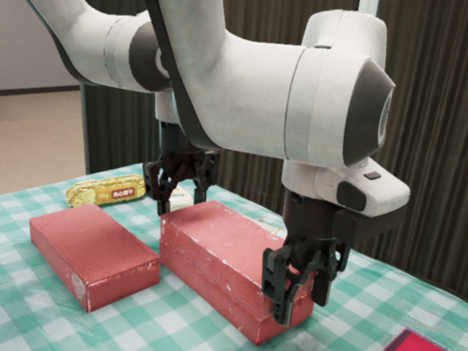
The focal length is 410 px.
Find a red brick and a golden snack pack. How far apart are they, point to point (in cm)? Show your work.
Red brick: pixel (100, 250), depth ≈ 61.6 cm
Golden snack pack: pixel (74, 197), depth ≈ 83.4 cm
Difference in the image plane ≈ 14.3 cm
Depth difference = 83.4 - 61.6 = 21.8 cm
Total distance = sqrt(difference in the image plane^2 + depth difference^2) = sqrt(14.3^2 + 21.8^2) = 26.1 cm
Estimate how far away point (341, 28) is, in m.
0.348
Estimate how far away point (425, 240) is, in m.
0.806
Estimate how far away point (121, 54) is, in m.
0.495
